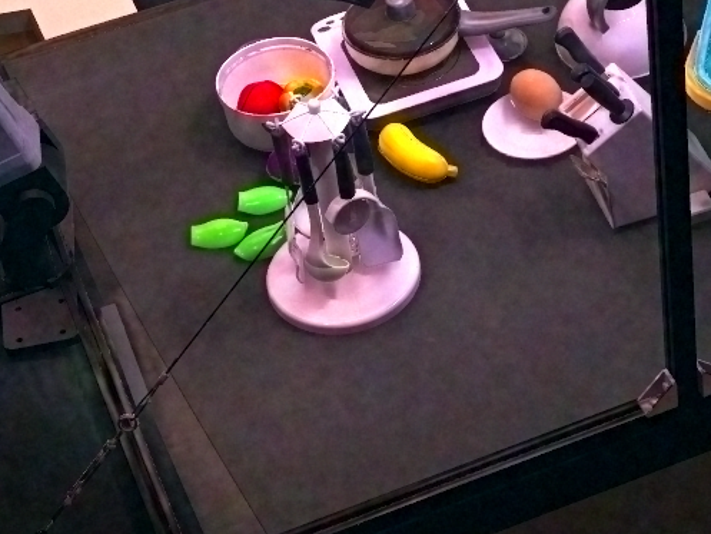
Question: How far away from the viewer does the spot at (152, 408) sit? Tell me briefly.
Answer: Maybe 2.00 m.

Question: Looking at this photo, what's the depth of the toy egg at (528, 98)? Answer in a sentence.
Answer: The depth is 2.17 m.

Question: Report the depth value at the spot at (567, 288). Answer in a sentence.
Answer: The depth is 2.04 m.

